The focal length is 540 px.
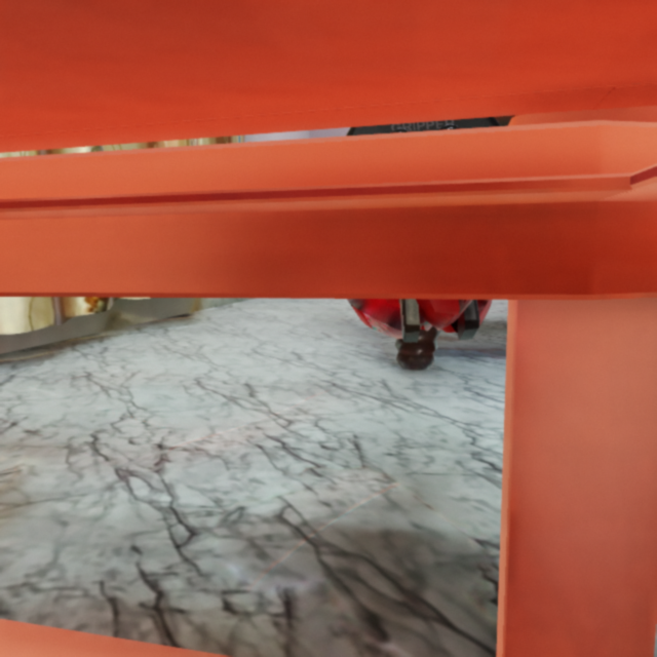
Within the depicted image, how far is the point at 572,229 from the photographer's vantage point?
4.09 inches

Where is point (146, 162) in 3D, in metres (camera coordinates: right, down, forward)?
(-0.041, -0.037, 0.121)

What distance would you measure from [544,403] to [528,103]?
71 millimetres

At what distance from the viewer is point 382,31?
82mm

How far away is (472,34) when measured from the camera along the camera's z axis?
3.28 inches

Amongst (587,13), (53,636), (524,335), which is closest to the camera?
(587,13)

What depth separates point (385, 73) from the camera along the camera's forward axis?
0.332 ft

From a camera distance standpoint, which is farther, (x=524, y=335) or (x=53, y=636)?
(x=53, y=636)

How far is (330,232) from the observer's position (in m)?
0.114

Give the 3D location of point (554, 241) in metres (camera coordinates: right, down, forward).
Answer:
(0.044, -0.017, 0.105)

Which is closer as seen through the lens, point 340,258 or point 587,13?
point 587,13

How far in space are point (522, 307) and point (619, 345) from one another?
23 millimetres

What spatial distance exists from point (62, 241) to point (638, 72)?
129 millimetres

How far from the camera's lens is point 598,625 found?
13.4 cm

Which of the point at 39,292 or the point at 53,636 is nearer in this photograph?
the point at 39,292

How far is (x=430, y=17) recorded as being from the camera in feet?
0.253

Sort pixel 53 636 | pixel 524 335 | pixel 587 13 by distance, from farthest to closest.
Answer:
pixel 53 636 → pixel 524 335 → pixel 587 13

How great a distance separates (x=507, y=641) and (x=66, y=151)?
96.3cm

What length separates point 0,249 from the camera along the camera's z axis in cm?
13.3

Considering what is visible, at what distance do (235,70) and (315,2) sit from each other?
31 millimetres

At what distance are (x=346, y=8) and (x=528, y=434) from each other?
102 millimetres

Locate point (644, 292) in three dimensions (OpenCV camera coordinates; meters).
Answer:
(0.063, -0.007, 0.107)

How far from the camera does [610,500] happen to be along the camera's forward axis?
129 millimetres
